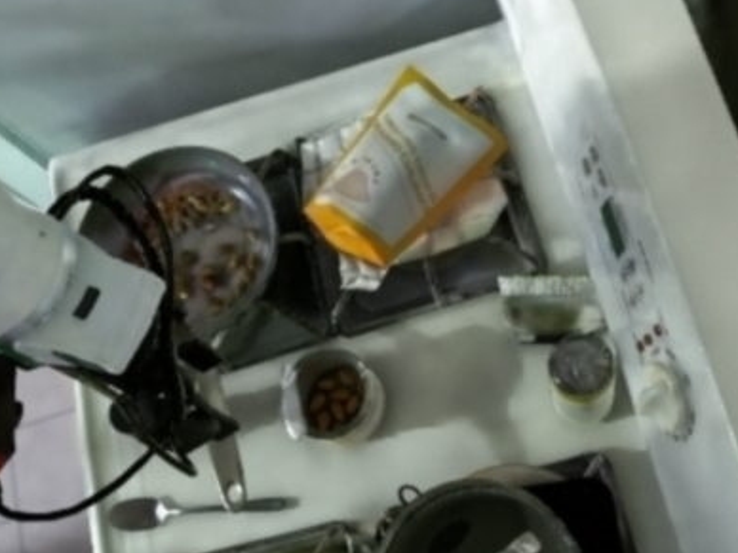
[request] is point [575, 208] further away than 41 inches from cam
[reply] No.
[request] is the open can at [301, 394] further away than 20 inches from cam
[reply] Yes.
[request] is the grey frying pan at [252, 209] further away than 70 inches from cam
[reply] No.
[request] is point [369, 276] further away than 80 inches from cam
[reply] No.
[request] is point [571, 424] further away than 75 inches from cam
[reply] No.
[request] is point [725, 198] further away than 13 inches from cam
[reply] Yes.
[request] Range to point [567, 48]?
[reply] 29.7 inches.
[request] In this picture, how far from the camera is point [69, 56]?
[reply] 39.0 inches.
